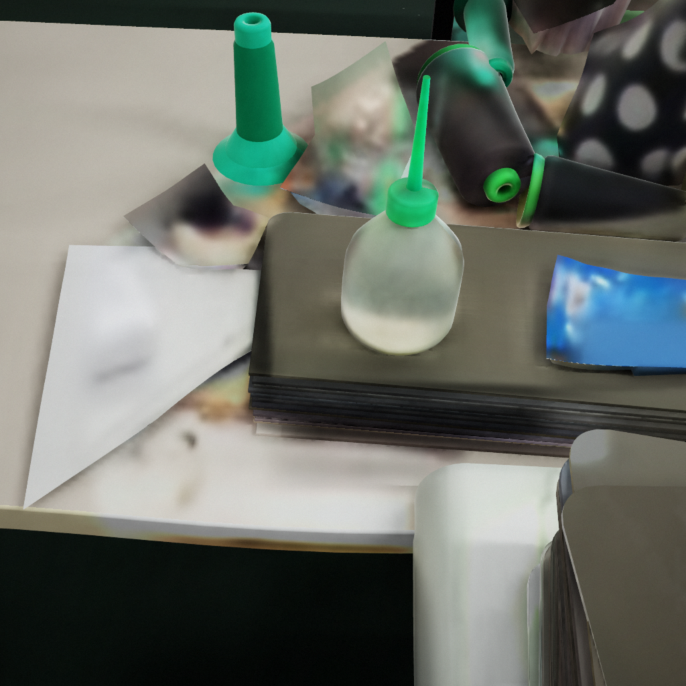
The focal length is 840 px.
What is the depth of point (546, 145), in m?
0.663
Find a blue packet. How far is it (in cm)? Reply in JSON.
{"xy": [645, 321], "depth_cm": 47.7}
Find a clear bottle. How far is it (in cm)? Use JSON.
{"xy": [418, 299], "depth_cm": 43.8}
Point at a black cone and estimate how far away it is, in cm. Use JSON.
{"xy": [463, 112], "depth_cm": 59.0}
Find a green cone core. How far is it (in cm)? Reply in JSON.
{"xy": [252, 149], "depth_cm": 61.6}
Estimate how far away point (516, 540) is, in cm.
38.5
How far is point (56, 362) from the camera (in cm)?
48.6
